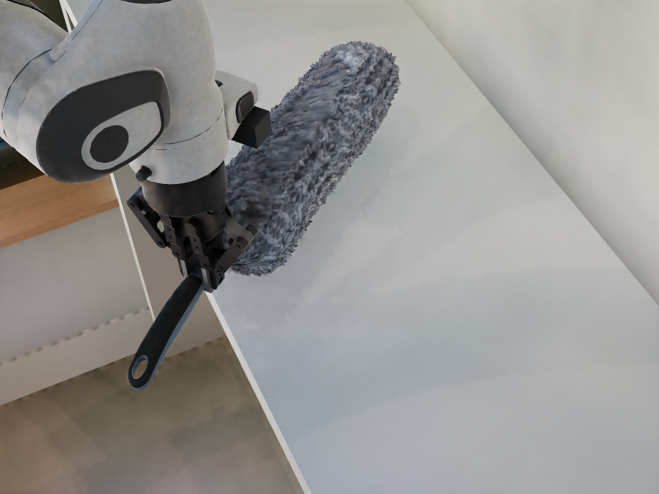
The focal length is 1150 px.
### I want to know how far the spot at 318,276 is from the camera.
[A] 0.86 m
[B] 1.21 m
B

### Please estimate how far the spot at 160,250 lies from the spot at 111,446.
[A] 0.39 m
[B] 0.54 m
A

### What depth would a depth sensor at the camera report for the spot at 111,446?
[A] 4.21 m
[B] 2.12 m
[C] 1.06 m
B

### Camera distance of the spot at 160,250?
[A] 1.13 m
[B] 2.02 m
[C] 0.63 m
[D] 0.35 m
B

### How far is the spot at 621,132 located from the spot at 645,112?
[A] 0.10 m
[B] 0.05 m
B

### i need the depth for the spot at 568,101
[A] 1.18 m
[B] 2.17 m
A

